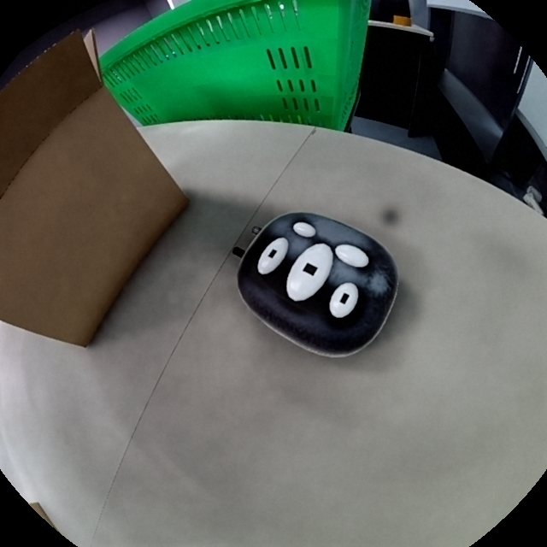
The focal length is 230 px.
Query: Say how far the spot at column 362, row 394 is from the black rounded gadget at column 339, row 314. Give it in meters. Return JSON.
Result: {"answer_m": 0.044}
Query: Say how far the spot at column 524, row 232 is from the brown cardboard box at column 60, row 130. Give it in meters. Return JSON.
Result: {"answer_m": 0.285}
Query: Say how far the spot at column 280, row 430 is from the spot at column 105, row 129. Give it in meters. Return JSON.
Result: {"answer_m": 0.170}
Query: Say how far the spot at column 123, row 258 is from the spot at column 210, row 255. Give it in meters. Return JSON.
Result: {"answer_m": 0.062}
Query: What distance separates the brown cardboard box at column 60, row 130 from the camera? Give it in meters. Return JSON.
Result: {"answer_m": 0.060}
Query: Distance of the spot at column 210, row 255 from the lens? Give it in meters. Return JSON.
Result: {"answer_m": 0.133}
Query: How much further from the lens than the black rounded gadget at column 339, row 314 is the spot at column 123, row 258? Give it in meters. Return JSON.
Result: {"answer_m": 0.055}
